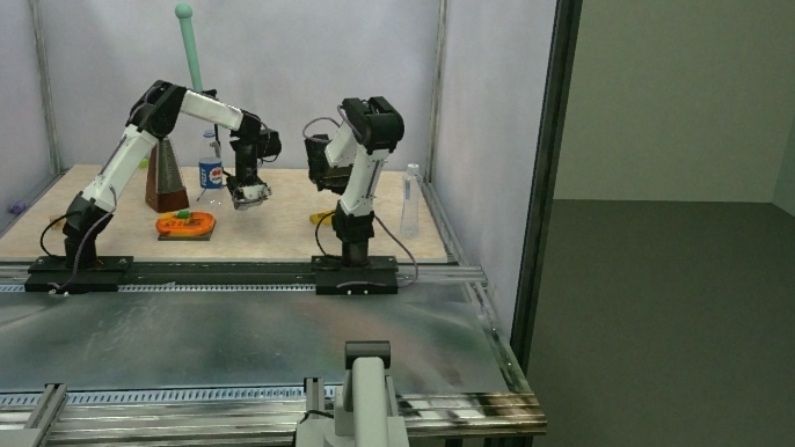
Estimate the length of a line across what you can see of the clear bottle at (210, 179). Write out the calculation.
Actual size: about 22.2 cm
Opposite edges: (209, 129), (211, 208)
Apparent size = sqrt((211 - 209)^2 + (208 - 129)^2) = 79 px
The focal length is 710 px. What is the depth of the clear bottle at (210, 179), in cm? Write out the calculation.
Distance from the camera = focal length * actual size / apparent size = 710 * 22.2 / 79 = 199.5 cm
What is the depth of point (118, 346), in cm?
134.3
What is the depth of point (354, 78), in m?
2.311
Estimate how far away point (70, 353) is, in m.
1.311
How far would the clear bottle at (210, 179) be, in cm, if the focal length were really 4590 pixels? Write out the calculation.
Distance from the camera = focal length * actual size / apparent size = 4590 * 22.2 / 79 = 1289.8 cm
